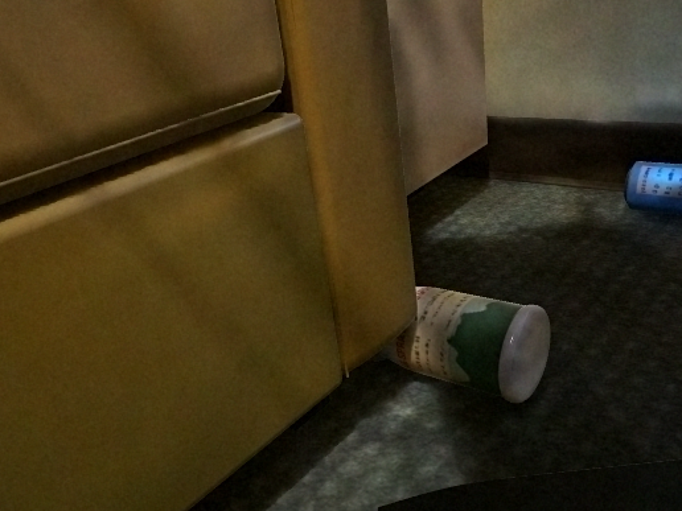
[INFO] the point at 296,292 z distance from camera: 479 mm
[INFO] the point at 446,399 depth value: 622 mm
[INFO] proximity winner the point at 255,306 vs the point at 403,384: the point at 255,306
